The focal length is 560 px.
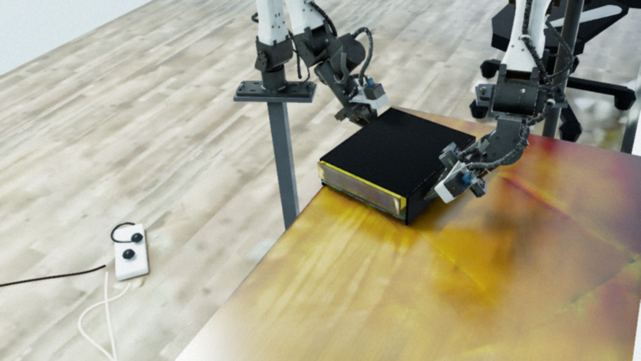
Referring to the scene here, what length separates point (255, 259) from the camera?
203.3 centimetres

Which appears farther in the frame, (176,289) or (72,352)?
(176,289)

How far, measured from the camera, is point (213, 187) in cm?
239.1

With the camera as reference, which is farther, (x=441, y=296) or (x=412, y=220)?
(x=412, y=220)

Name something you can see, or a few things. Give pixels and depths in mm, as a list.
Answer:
- white power strip (135, 253): 2055 mm

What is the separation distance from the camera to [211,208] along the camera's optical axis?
228.1 cm

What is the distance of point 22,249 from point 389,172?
1709 mm

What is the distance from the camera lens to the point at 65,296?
1950mm

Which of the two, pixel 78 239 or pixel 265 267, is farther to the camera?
pixel 78 239

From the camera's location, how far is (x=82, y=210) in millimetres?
2326

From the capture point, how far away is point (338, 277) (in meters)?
0.948

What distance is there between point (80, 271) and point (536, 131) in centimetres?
201.0

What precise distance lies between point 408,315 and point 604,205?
0.459 m

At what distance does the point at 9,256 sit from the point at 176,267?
67.0 centimetres

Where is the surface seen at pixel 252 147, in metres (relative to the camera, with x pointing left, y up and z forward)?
(0.317, 0.154, 2.617)

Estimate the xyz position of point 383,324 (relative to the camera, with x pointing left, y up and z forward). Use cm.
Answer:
(-9.7, -22.3, 86.4)

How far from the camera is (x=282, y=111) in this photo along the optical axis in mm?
1491

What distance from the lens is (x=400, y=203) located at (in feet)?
3.295
